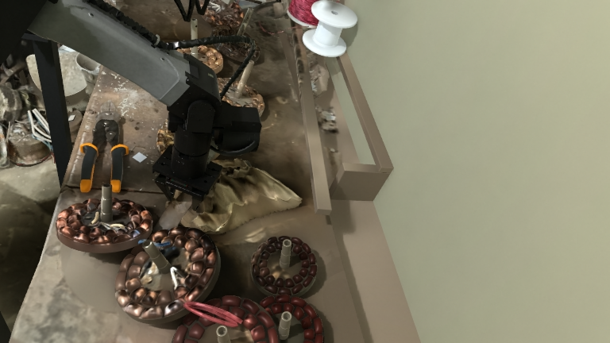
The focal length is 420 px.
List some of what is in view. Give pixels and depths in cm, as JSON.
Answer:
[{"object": "copper-brown stator", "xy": [172, 255], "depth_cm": 67.3}, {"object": "empty white spool", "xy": [342, 17], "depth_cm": 116.9}]

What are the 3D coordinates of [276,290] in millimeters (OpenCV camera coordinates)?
(-49, 200, 711)

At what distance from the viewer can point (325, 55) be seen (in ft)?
3.914

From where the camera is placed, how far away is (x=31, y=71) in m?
1.610

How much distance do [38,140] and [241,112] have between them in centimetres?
138.6

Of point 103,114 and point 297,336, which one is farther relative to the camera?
point 103,114

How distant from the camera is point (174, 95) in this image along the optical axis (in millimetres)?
555

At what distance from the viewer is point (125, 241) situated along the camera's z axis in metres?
0.650

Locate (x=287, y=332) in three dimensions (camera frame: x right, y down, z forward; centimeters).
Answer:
(-2.6, 24.5, 64.4)

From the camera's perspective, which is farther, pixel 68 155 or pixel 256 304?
pixel 68 155

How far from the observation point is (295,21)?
50.61 inches

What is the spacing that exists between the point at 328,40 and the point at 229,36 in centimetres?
68.4

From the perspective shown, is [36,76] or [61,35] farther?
[36,76]

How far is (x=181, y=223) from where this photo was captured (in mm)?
755

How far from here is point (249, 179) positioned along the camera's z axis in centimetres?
82.0

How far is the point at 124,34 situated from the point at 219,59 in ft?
1.934

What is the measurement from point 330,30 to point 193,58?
26.29 inches

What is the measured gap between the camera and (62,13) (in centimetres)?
44.6
